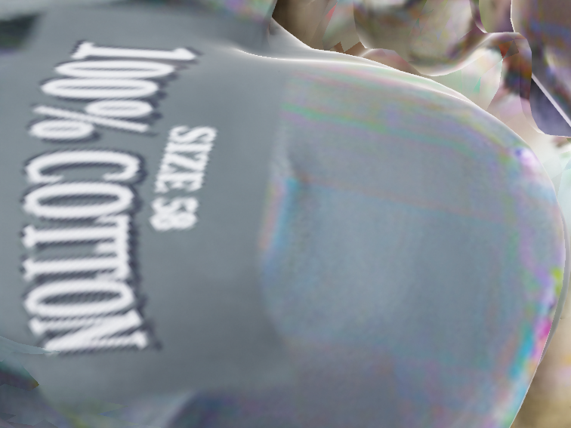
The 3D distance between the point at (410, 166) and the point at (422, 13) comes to 11.7cm.
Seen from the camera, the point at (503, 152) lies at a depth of 19.5cm.
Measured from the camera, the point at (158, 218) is 15.6cm away.
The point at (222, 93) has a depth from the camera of 18.6cm.
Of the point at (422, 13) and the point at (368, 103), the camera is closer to the point at (368, 103).
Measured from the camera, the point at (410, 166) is 18.6cm away.
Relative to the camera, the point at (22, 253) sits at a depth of 14.7cm.
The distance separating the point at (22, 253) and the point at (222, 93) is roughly 6.9cm.
